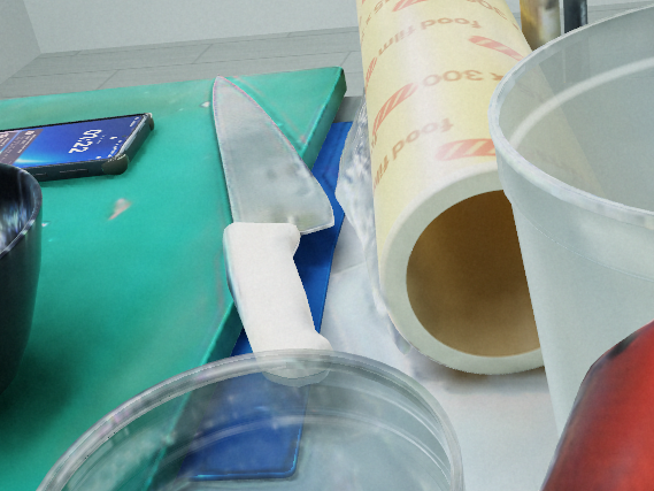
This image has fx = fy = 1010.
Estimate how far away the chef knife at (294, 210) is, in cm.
56.6
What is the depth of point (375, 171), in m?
0.479
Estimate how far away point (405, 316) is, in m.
0.427
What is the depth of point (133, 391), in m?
0.448
